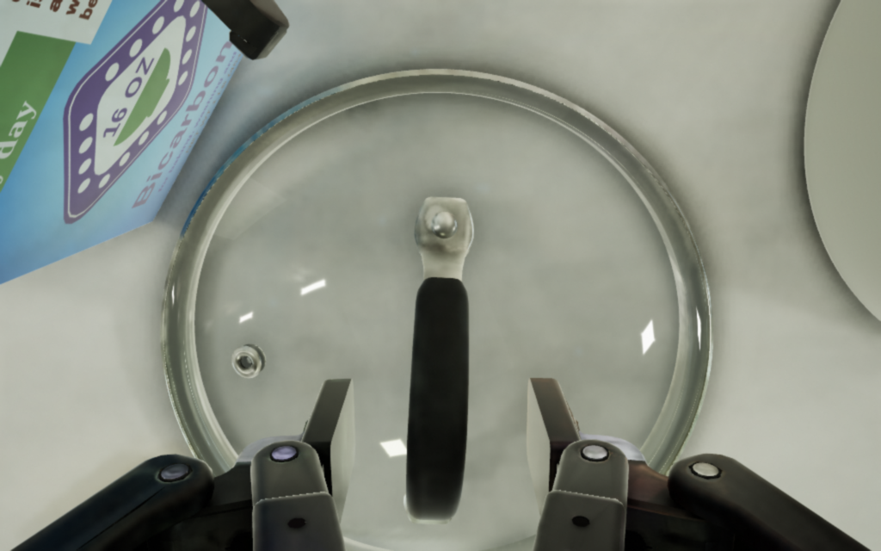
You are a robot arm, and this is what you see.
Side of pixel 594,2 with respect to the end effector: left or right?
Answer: right
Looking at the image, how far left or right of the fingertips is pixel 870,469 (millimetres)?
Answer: right by 146 millimetres
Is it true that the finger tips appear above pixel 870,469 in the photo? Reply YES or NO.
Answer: YES
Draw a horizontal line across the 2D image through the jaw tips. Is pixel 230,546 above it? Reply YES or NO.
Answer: NO
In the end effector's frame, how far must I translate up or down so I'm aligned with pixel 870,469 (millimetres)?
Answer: down by 46 millimetres
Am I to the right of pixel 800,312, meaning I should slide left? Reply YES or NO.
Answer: NO
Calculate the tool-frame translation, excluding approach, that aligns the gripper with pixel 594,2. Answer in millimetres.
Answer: right by 44 millimetres; up by 103 millimetres
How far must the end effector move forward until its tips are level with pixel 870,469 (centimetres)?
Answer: 5.3 centimetres
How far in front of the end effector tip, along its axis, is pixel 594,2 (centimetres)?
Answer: 5.3 centimetres
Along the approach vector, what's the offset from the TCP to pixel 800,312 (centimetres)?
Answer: 5.3 centimetres
